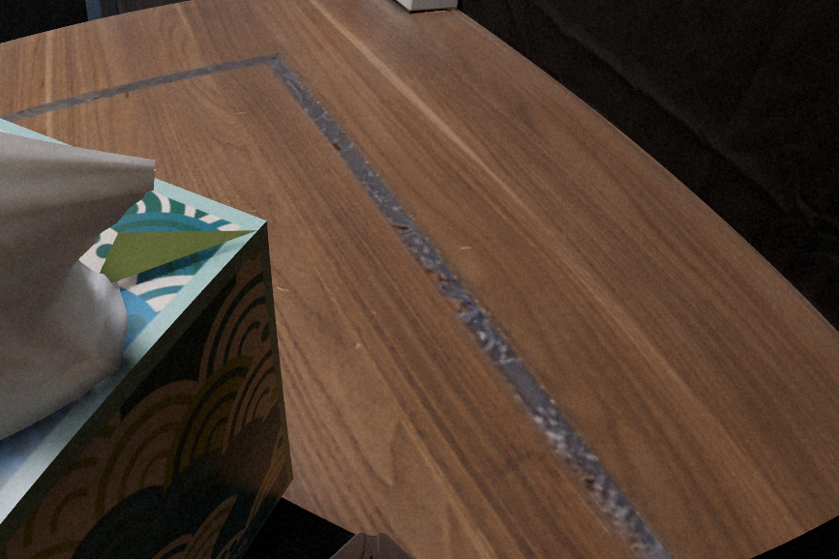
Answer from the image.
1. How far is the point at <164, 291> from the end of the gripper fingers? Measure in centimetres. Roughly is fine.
6 centimetres
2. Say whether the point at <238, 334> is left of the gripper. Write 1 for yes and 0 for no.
1
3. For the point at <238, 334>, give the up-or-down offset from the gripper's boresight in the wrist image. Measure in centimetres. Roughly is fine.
Up by 2 centimetres
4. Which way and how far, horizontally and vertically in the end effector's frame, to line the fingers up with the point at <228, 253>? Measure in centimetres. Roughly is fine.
Left by 3 centimetres, up by 4 centimetres
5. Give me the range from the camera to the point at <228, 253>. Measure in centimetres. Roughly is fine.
13 centimetres
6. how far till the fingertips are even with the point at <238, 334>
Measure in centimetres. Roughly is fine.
5 centimetres
